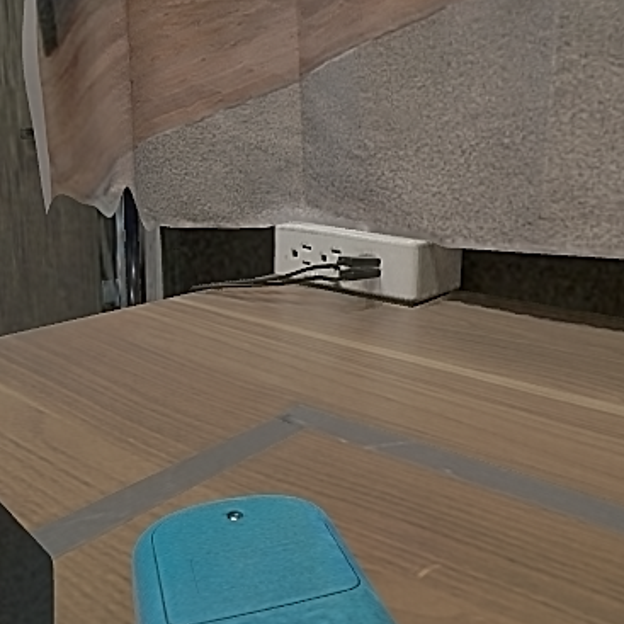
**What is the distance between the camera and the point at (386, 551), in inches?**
~8.7 in

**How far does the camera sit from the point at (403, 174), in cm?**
~50.5 cm

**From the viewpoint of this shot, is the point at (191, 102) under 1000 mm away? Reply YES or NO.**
YES

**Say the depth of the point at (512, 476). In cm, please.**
~26.4 cm

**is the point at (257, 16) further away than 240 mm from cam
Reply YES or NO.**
YES

